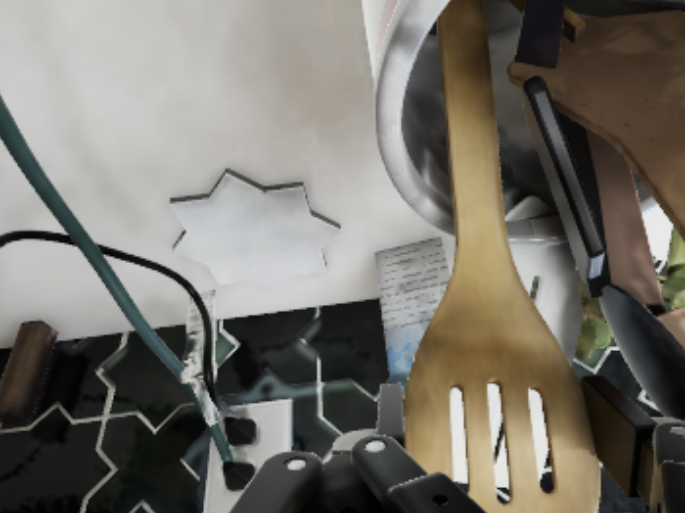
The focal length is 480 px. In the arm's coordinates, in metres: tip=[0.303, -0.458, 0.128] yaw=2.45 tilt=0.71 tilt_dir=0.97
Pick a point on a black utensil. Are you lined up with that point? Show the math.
Black utensil: at (543, 104)
Where the gripper would land if lowered straight down: (449, 234)
Error right in the picture ≈ 0.026 m
Error up in the picture ≈ 0.061 m
Picture right, in the arm's axes = (cos(yaw), sin(yaw)) = (cos(2.45), sin(2.45)) = (-0.770, 0.638)
Picture up, in the arm's axes = (-sin(yaw), cos(yaw)) = (-0.638, -0.770)
Move = error right × picture right + error up × picture up = 0.026 × (-0.770, 0.638) + 0.061 × (-0.638, -0.770) = (-0.059, -0.030) m
Goal = tip + move = (0.303, -0.458) + (-0.059, -0.030) = (0.244, -0.488) m
Length of the move = √((-0.059)² + (-0.030)²) = 0.066 m
Lined up (within 0.02 m)? 0.066 ≥ 0.02, so no
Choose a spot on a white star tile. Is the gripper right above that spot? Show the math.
White star tile: at (288, 237)
Where the gripper would land if lowered straight down: (449, 234)
Error right in the picture ≈ -0.105 m
Error up in the picture ≈ -0.162 m
Picture right, in the arm's axes = (cos(yaw), sin(yaw)) = (cos(2.45), sin(2.45)) = (-0.770, 0.638)
Picture up, in the arm's axes = (-sin(yaw), cos(yaw)) = (-0.638, -0.770)
Move = error right × picture right + error up × picture up = -0.105 × (-0.770, 0.638) + (-0.162) × (-0.638, -0.770) = (0.184, 0.058) m
Goal = tip + move = (0.303, -0.458) + (0.184, 0.058) = (0.487, -0.400) m
Length of the move = √(0.184² + 0.058²) = 0.193 m
Lined up (within 0.02 m)? 0.193 ≥ 0.02, so no
